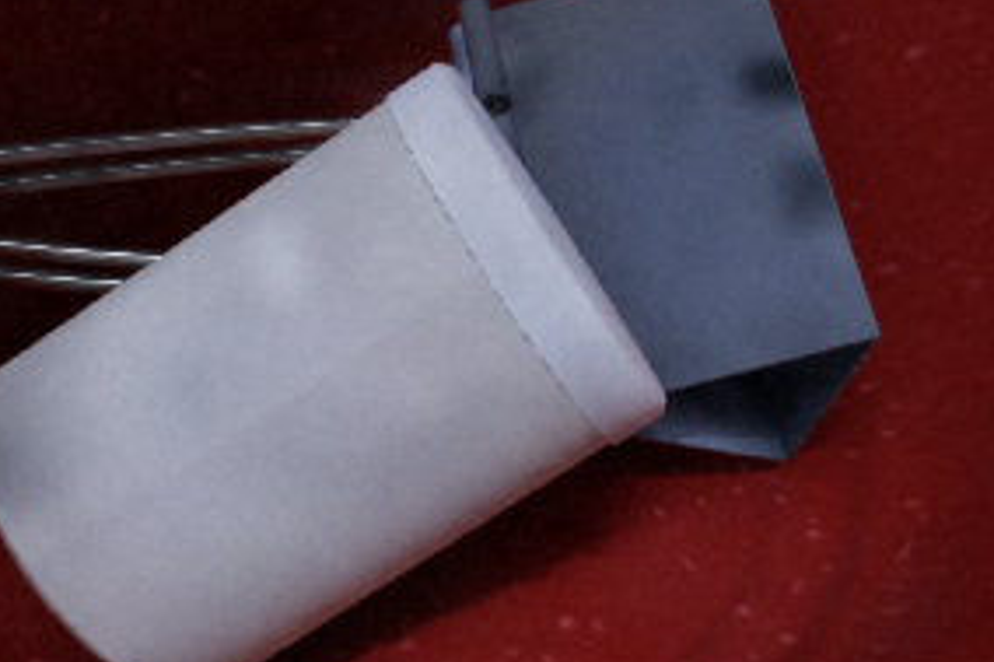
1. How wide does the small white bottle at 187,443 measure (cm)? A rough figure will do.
Approximately 4 centimetres
